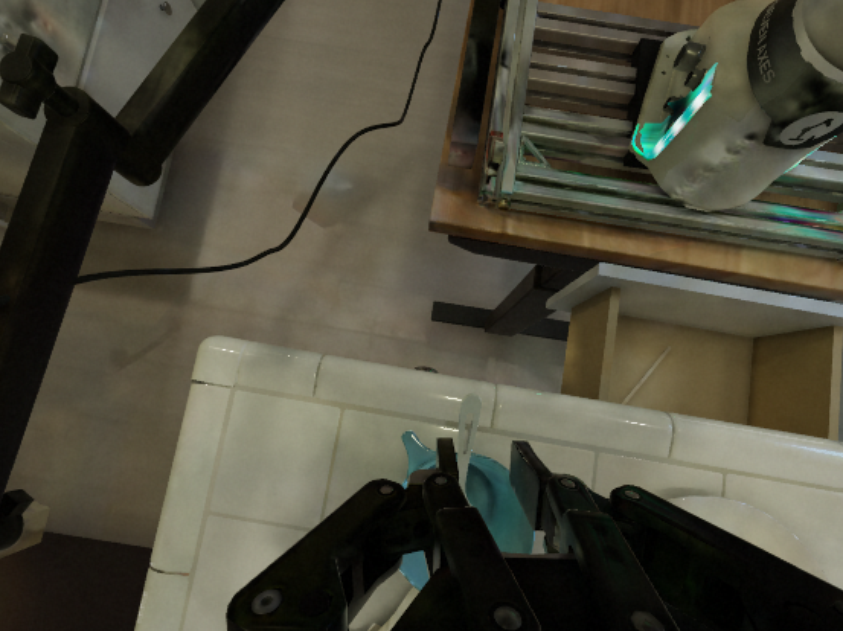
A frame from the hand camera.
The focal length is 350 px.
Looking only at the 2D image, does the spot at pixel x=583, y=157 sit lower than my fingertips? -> no
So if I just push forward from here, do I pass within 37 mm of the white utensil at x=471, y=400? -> yes
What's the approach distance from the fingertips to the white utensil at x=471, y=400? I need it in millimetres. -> 41
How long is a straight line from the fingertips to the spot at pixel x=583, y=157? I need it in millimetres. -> 443
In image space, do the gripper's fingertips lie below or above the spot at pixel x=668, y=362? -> below
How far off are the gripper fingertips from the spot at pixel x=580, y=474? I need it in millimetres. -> 178
